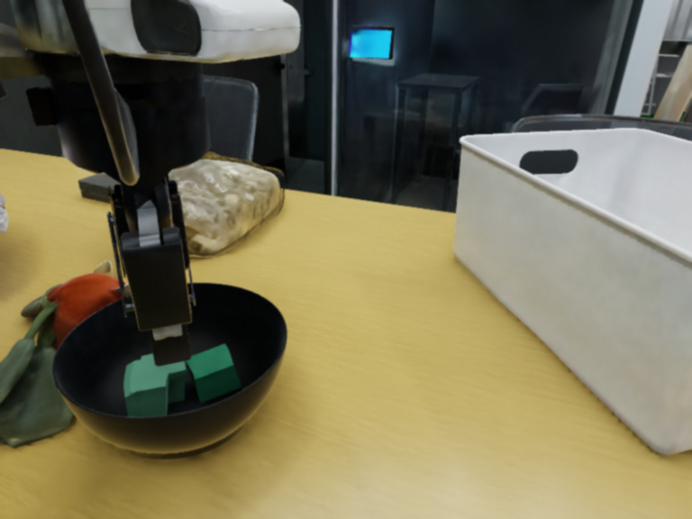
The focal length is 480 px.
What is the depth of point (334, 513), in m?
0.32
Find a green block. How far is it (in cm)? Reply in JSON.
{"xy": [208, 364], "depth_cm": 40.0}
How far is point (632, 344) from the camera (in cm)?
37.3
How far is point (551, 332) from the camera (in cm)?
46.9
